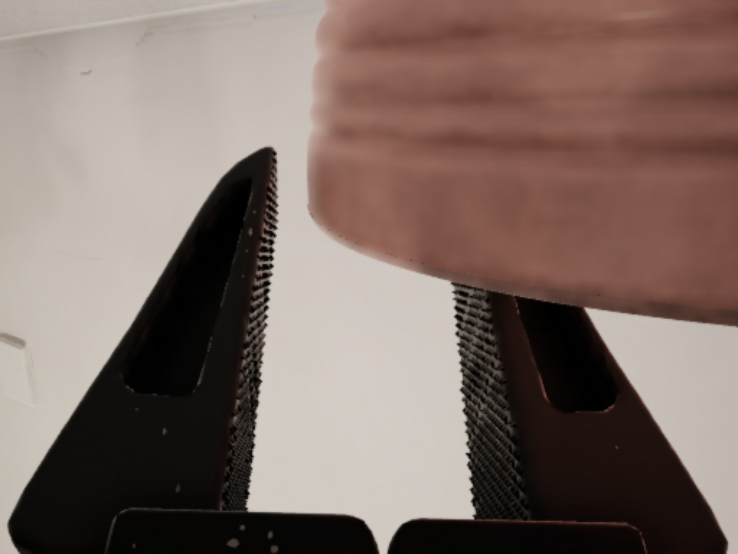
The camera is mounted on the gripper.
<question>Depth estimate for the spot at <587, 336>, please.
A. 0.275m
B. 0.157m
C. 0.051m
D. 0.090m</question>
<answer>D.</answer>
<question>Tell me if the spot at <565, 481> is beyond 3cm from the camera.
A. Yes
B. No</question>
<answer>A.</answer>
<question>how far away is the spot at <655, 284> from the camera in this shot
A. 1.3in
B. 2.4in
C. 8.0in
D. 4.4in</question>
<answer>B.</answer>
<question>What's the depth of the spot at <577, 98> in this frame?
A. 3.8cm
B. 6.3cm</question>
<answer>B.</answer>
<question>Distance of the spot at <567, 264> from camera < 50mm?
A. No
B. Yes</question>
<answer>A.</answer>
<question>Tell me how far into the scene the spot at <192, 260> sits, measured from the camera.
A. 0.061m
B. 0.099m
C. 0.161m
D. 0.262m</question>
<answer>B.</answer>
